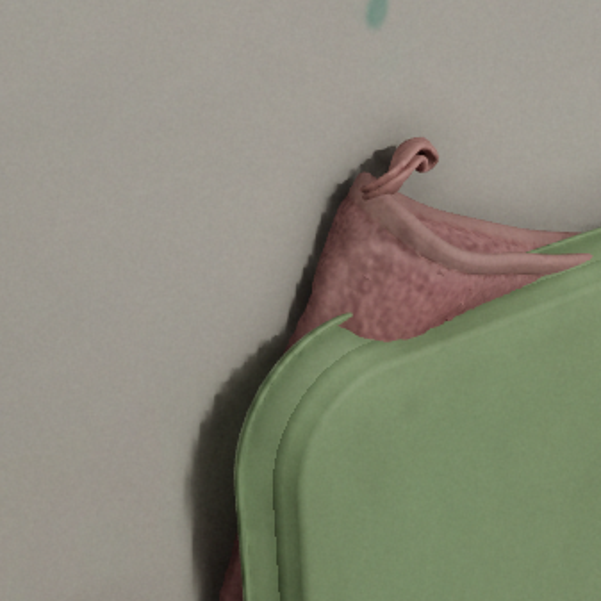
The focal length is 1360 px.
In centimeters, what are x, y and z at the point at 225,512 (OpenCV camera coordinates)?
(-1.8, 5.1, 32.6)

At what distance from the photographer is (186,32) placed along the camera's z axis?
28.2cm

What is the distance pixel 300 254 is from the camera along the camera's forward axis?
31.7 centimetres

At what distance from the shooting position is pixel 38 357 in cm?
28.4

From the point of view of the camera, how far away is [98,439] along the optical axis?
29.9cm

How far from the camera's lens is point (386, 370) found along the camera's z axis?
30.5 centimetres

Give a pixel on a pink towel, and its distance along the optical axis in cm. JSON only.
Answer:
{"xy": [430, 271], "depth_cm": 30.5}

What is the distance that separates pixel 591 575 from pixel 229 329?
138 millimetres

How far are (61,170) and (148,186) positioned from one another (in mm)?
20

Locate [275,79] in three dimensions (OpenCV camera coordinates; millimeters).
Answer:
(-5, -48, 298)

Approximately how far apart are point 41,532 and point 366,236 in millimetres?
96

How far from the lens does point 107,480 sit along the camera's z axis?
0.30m

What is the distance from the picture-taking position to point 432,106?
0.33m

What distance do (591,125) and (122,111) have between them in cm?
14.1

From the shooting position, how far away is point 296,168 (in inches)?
12.15
